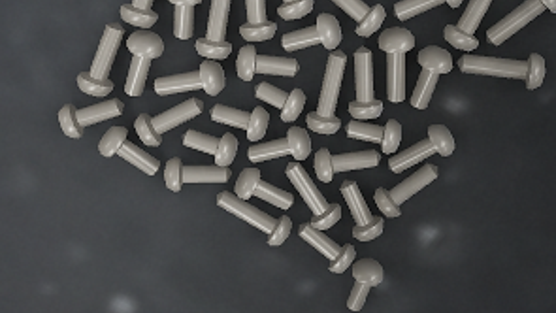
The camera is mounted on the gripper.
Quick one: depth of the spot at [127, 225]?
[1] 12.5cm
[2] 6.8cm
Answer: [1] 12.5cm
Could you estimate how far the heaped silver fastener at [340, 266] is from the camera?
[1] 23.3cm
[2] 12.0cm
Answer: [2] 12.0cm
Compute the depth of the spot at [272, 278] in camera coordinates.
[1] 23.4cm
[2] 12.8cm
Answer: [2] 12.8cm
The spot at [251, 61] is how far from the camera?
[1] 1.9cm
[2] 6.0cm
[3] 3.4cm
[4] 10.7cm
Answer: [4] 10.7cm
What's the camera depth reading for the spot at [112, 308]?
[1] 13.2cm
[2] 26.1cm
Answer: [1] 13.2cm
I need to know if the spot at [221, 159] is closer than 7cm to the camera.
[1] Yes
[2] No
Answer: [2] No
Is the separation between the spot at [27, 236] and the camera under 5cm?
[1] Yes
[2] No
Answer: [2] No
